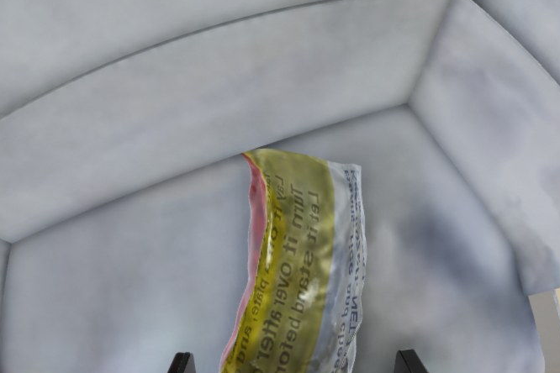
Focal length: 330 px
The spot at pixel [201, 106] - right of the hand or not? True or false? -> False.
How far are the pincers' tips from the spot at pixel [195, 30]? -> Approx. 134 millimeters.
